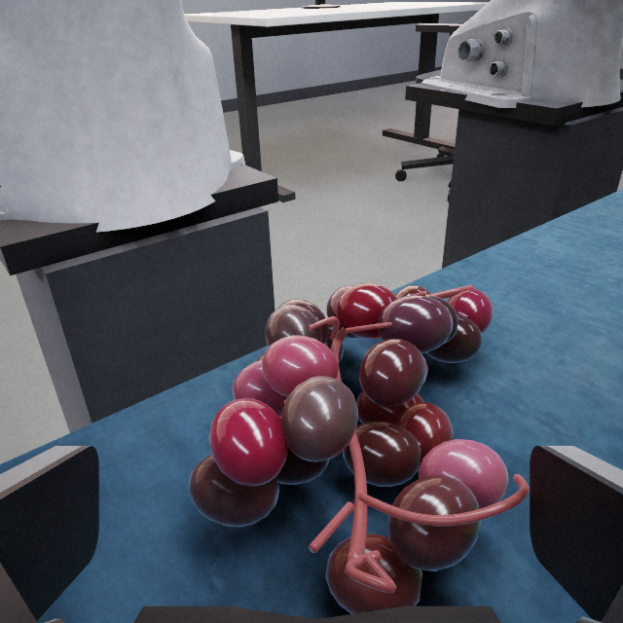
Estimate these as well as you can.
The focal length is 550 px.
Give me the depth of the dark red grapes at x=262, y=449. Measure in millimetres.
119 millimetres.

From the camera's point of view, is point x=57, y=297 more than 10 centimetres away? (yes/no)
Yes.

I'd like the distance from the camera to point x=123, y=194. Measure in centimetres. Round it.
30 centimetres.

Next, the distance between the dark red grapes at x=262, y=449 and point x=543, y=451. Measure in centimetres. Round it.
6 centimetres.

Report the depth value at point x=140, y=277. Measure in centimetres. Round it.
32 centimetres.

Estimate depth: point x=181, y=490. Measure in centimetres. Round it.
16 centimetres.

